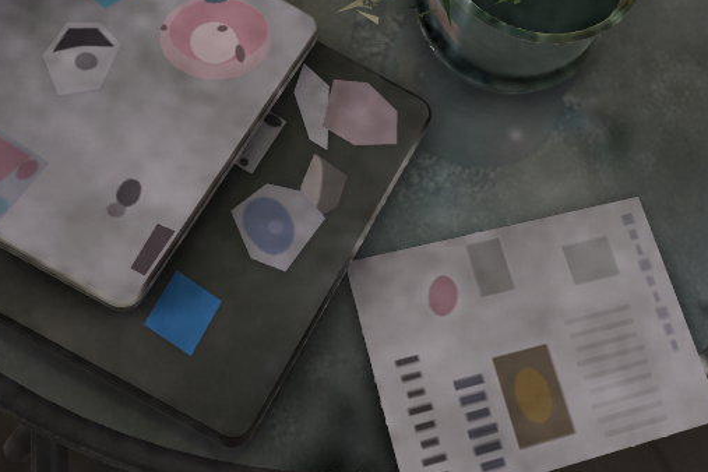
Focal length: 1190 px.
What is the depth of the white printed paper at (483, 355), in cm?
77.9
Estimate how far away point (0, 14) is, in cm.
70.7
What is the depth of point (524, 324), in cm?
74.7
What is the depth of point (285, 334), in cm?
68.4
